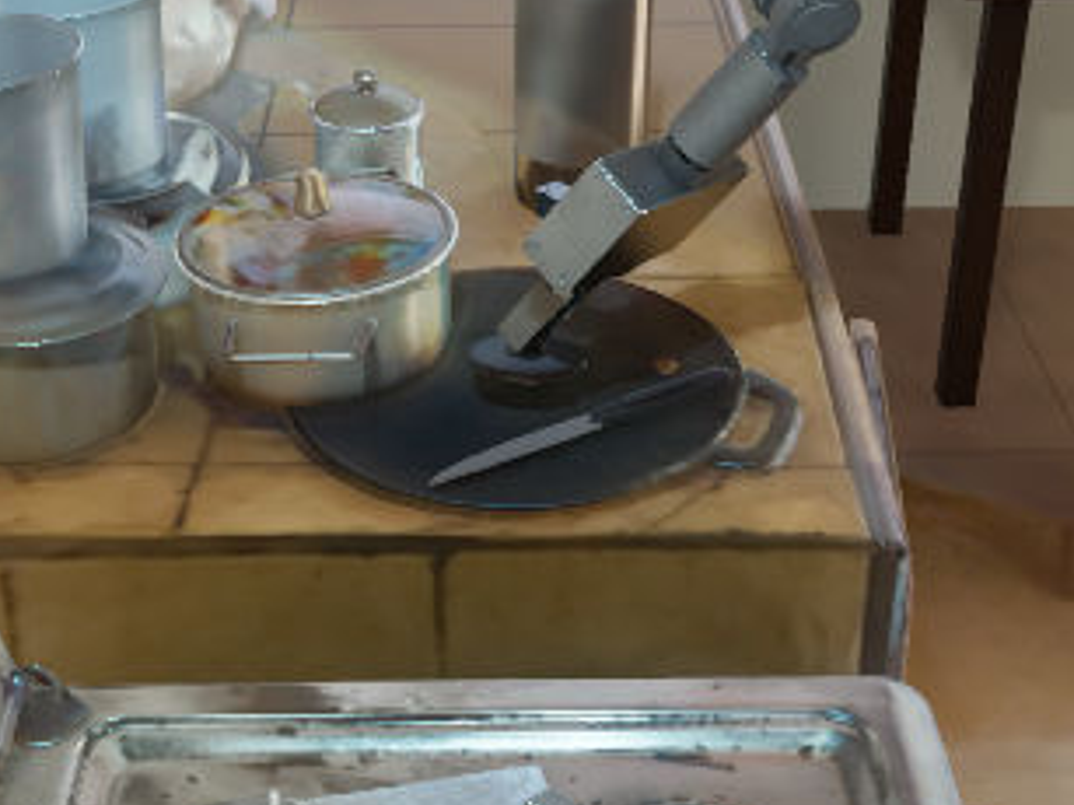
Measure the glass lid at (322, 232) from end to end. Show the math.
True size: about 19.2 cm
Edges: (175, 244), (454, 222)
Apparent size = sqrt((454 - 175)^2 + (244 - 222)^2) = 280 px
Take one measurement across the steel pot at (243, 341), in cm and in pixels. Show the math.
True size: about 17.5 cm
Edges: (196, 324), (450, 293)
Apparent size = sqrt((450 - 196)^2 + (324 - 293)^2) = 256 px
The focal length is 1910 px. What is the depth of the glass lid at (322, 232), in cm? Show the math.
Depth = focal length * true size / apparent size = 1910 * 19.2 / 280 = 131.0 cm
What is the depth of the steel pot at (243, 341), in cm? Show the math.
Depth = focal length * true size / apparent size = 1910 * 17.5 / 256 = 130.6 cm
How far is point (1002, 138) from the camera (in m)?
2.881
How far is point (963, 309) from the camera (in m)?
3.027
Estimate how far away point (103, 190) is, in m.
1.464
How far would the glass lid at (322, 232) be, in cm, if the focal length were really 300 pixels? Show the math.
Depth = focal length * true size / apparent size = 300 * 19.2 / 280 = 20.6 cm
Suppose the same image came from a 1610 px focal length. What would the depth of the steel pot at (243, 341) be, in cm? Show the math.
Depth = focal length * true size / apparent size = 1610 * 17.5 / 256 = 110.1 cm
